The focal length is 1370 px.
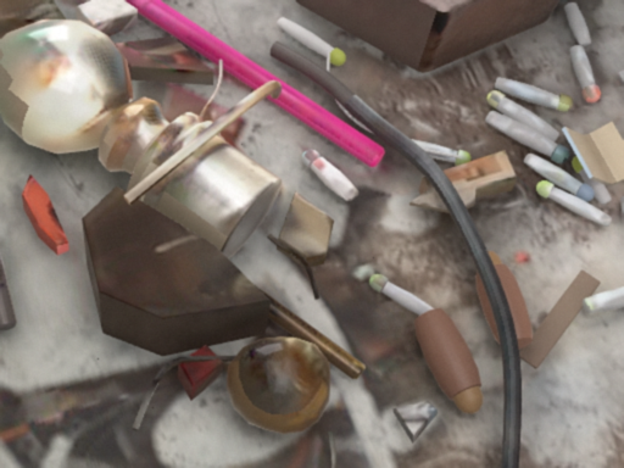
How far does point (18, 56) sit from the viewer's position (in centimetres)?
44.0

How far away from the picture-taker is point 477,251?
1.472ft

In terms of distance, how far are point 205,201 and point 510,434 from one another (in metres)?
0.119

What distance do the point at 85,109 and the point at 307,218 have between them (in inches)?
3.20

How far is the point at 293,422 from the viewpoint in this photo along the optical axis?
415 mm

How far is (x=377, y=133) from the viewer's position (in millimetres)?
474

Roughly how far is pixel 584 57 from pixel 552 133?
0.036 meters

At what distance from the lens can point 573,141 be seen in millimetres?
477

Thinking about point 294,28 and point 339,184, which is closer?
point 339,184

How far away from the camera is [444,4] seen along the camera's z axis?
461 mm

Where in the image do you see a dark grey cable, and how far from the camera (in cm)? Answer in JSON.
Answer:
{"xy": [503, 313], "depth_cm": 43.8}

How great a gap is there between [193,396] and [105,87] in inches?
4.07

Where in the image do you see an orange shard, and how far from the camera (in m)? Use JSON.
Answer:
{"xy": [43, 226], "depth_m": 0.447}

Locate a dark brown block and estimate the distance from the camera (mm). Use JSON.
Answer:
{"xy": [204, 301], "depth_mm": 419}

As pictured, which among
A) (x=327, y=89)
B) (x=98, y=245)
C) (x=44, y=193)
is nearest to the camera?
(x=98, y=245)

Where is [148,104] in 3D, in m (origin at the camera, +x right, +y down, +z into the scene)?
(-0.053, -0.042, 0.446)

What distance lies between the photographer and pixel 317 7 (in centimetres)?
50.5

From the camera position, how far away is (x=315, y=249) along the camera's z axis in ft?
1.488

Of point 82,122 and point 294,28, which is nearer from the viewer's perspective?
point 82,122

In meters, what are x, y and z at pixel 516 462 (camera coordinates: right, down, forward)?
(0.062, 0.070, 0.420)
